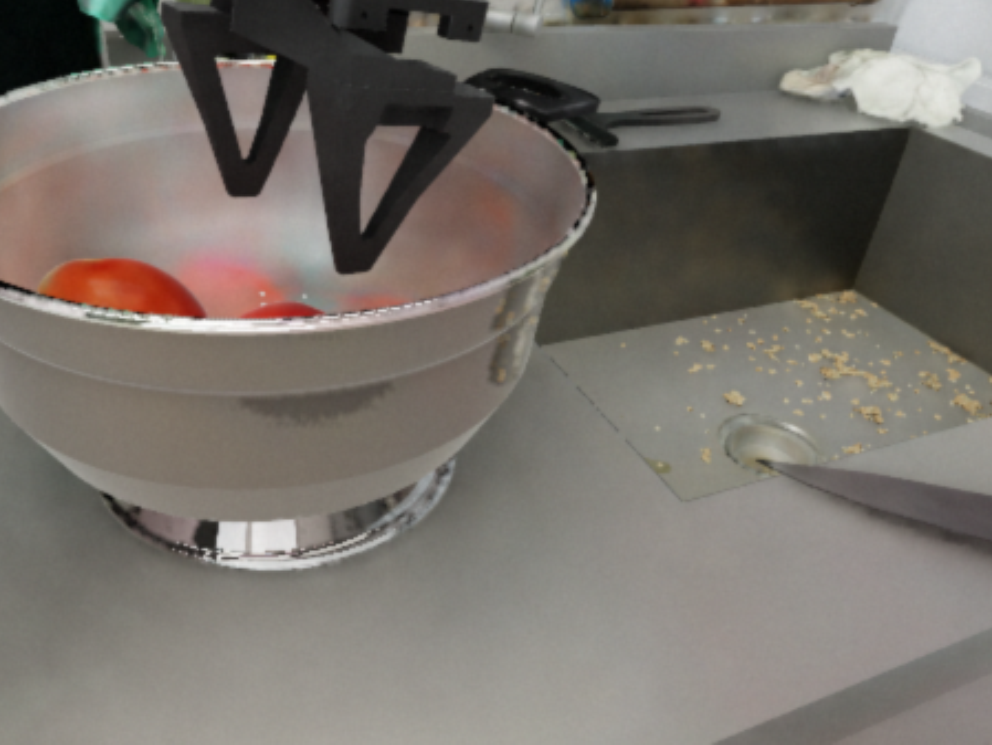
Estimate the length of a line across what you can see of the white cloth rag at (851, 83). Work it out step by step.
Real size ~ 18.8 cm
Edge pixels: (782, 78), (962, 93)
Size in pixels = sqrt((962 - 782)**2 + (93 - 78)**2) = 181 px
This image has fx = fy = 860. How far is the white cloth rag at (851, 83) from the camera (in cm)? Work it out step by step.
Depth = focal length * real size / size in pixels = 860 * 18.8 / 181 = 89.3 cm
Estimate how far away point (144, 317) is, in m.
0.22
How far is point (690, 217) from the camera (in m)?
0.84
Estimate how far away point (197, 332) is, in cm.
22.0
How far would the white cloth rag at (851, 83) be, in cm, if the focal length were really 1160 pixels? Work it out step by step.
Depth = focal length * real size / size in pixels = 1160 * 18.8 / 181 = 120.5 cm
